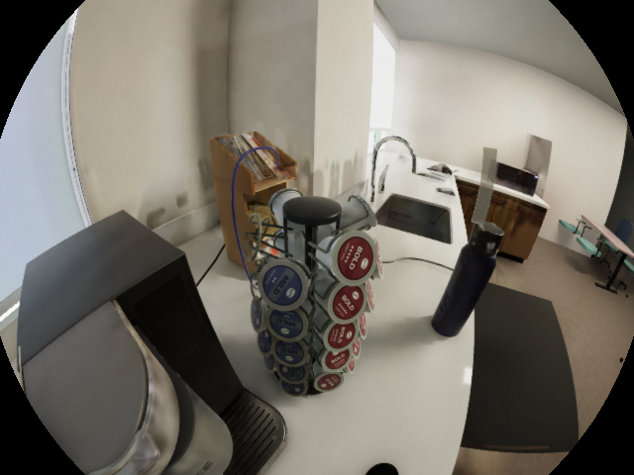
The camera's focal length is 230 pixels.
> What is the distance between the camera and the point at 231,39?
About 64.3 cm from the camera.
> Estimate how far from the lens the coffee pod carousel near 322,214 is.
The camera is 22.6 cm from the coffee pod carousel near 322,214.
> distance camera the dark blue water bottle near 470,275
38.4 cm, roughly.
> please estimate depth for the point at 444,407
Around 30.9 cm.
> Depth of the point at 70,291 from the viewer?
Approximately 11.6 cm.
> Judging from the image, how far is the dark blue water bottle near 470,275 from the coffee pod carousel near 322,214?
I get 35.5 cm.
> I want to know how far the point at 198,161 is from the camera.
It's 78.6 cm away.
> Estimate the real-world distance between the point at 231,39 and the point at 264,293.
Roughly 102.0 cm.
